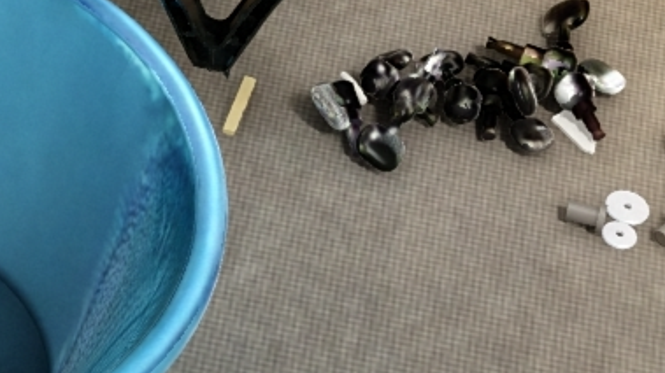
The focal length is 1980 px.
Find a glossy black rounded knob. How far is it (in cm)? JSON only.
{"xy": [371, 142], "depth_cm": 79.8}
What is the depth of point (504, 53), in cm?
84.6
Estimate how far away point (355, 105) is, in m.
0.810
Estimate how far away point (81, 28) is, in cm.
67.6
